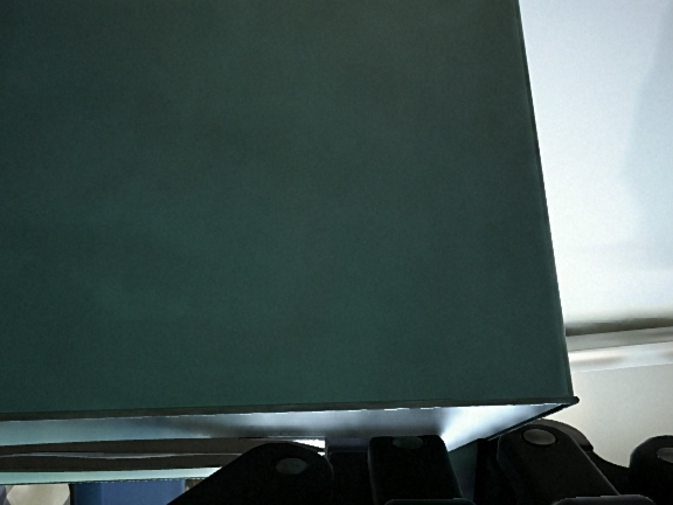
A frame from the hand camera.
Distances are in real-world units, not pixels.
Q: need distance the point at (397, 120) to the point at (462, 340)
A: 2.9 centimetres
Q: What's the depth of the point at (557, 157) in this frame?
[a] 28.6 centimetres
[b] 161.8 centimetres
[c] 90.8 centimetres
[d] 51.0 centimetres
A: [b]
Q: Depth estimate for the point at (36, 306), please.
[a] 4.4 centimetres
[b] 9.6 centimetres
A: [b]
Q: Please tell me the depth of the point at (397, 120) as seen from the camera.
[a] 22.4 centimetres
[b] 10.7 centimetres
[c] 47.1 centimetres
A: [b]
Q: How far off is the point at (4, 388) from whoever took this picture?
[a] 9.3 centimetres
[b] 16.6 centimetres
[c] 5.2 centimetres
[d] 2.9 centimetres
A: [a]
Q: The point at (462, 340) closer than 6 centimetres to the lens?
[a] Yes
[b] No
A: [b]
